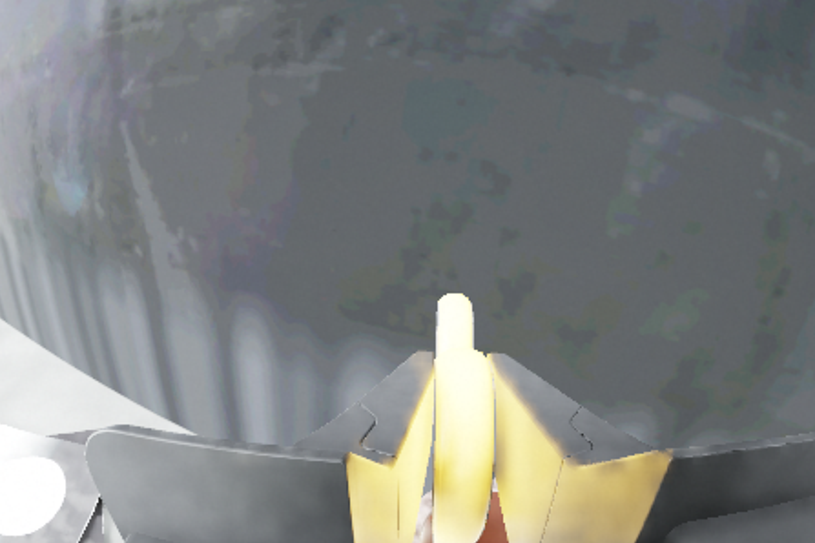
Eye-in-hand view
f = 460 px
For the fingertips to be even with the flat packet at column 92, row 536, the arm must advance 5 centimetres.
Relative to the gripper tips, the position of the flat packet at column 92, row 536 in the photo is lower.
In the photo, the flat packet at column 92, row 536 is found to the left of the gripper.
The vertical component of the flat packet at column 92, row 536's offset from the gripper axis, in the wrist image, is 17 centimetres down.
